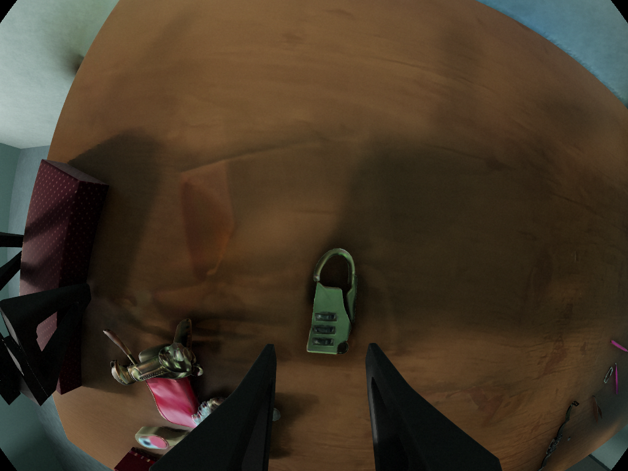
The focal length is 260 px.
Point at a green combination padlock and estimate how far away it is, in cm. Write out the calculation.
Pixel: (325, 307)
Edges: (314, 299), (355, 303)
Span in the image = sqrt((355 - 314)^2 + (303 - 299)^2) = 41 px
True span: about 2.1 cm
Distance from the camera = focal length * true span / span in the image = 260 * 2.1 / 41 = 13.3 cm
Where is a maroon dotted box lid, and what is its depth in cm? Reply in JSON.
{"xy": [56, 195], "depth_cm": 11.2}
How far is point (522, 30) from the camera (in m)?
0.139
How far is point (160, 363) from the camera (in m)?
0.115
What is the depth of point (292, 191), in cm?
13.9
